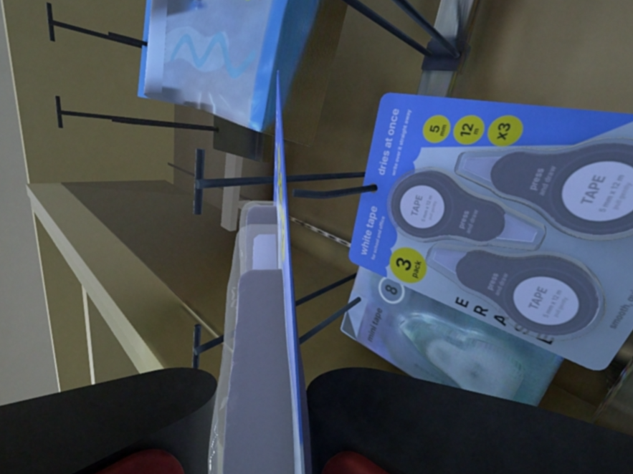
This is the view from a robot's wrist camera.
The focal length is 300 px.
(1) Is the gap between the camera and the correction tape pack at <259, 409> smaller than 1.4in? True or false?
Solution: false
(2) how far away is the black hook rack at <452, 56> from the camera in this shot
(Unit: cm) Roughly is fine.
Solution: 27cm
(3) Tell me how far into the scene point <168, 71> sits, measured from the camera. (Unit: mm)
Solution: 264mm
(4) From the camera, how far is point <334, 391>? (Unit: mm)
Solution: 66mm
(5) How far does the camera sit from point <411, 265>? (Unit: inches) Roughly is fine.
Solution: 9in
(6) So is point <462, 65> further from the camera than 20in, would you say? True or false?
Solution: false
